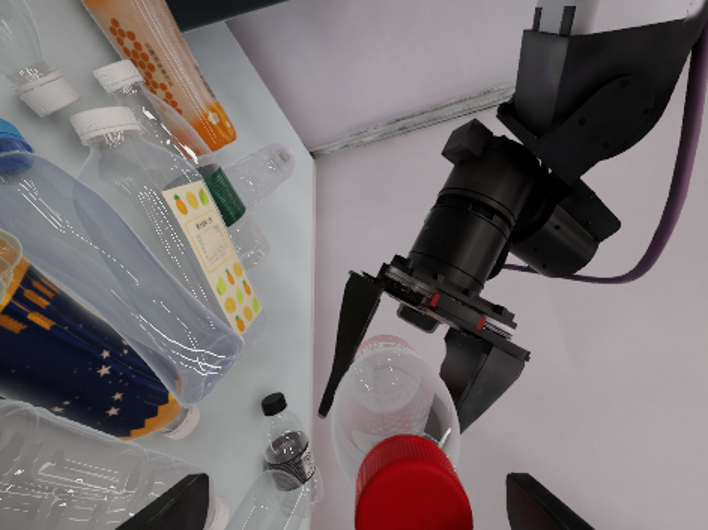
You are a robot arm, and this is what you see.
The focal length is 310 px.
How distant is the point at [102, 116] from the clear plastic bottle seen at [394, 394], in cm?
Answer: 27.7 cm
Is the clear plastic bottle seen at [394, 394] less than 30 cm away from where the picture was taken? Write 1 for yes and 0 for no.
Answer: 1
Check: the point at [624, 278] nearer than 30 cm to camera? Write 1 for yes and 0 for no.
Answer: 1
What's the range from the camera to the point at [445, 514], in cm?
Answer: 8.0 cm
How far off is the point at [205, 18] from whoever took this picture, in cm?
Answer: 36.3 cm
How far from the camera would you say the point at [197, 254] is, in cm?
Answer: 26.0 cm
